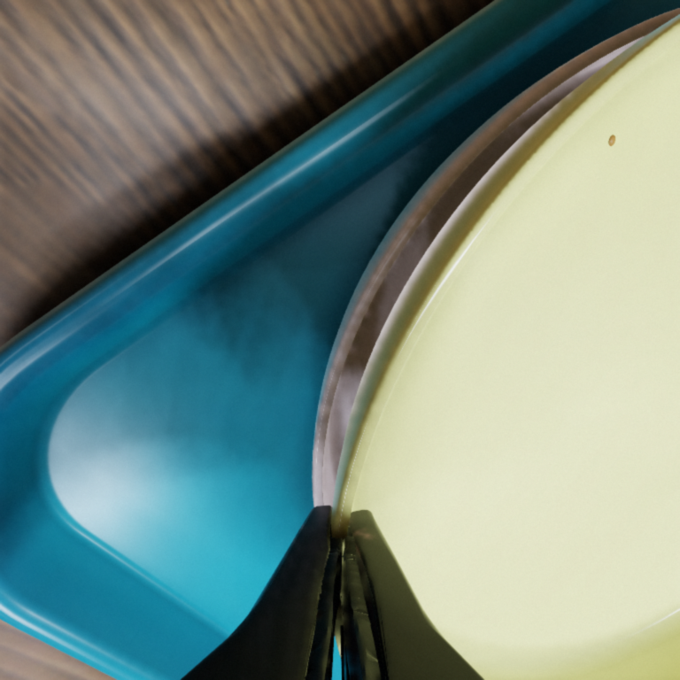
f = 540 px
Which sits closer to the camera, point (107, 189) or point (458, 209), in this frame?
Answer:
Pretty sure it's point (458, 209).
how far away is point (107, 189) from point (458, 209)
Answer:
Just about 66mm.
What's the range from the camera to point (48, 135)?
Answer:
Somewhere near 95mm.
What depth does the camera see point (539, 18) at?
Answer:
It's about 94mm away.
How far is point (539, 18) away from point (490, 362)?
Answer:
Somewhere around 61mm.
